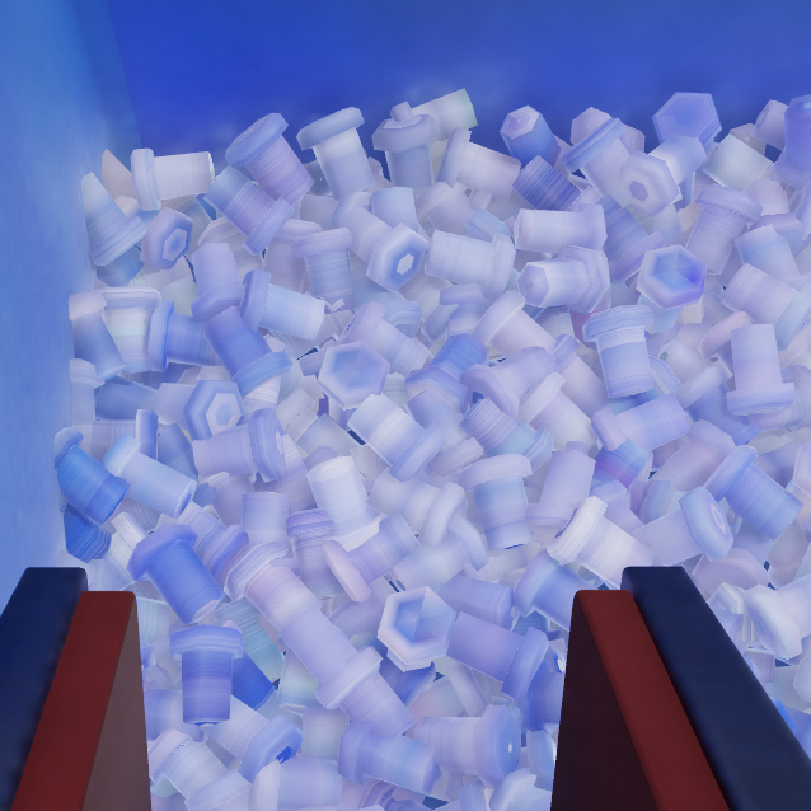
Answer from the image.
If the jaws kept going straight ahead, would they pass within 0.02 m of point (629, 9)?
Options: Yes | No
No

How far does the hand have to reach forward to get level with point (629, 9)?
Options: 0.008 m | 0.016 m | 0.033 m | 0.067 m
0.067 m

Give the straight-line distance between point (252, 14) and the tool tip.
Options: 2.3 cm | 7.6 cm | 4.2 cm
7.6 cm

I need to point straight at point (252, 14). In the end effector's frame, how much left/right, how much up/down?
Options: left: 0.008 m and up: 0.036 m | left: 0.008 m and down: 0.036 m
left: 0.008 m and up: 0.036 m

